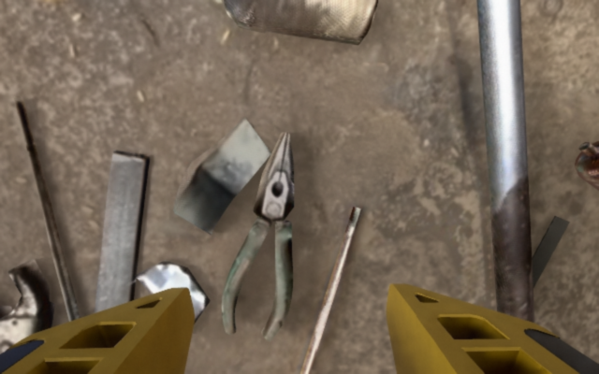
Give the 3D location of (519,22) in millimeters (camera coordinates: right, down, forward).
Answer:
(144, -107, 199)

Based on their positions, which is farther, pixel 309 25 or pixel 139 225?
pixel 139 225

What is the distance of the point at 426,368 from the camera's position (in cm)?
6.4

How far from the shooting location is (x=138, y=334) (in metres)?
0.064

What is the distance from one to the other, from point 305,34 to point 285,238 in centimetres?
14.4

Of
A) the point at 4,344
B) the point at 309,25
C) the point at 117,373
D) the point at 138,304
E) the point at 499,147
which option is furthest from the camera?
the point at 4,344

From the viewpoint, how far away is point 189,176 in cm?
23.3

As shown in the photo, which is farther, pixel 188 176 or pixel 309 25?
pixel 188 176

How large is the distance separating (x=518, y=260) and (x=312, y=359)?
0.578ft

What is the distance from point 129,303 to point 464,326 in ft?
0.272

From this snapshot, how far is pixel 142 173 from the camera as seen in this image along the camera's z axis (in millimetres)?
239

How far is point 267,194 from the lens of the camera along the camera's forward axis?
0.753 ft

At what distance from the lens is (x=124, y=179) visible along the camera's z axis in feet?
0.782

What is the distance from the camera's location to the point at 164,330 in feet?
0.242

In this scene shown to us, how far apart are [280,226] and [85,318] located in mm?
165

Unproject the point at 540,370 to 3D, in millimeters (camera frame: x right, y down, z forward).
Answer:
(42, 32, 53)

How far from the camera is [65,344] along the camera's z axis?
2.42 inches
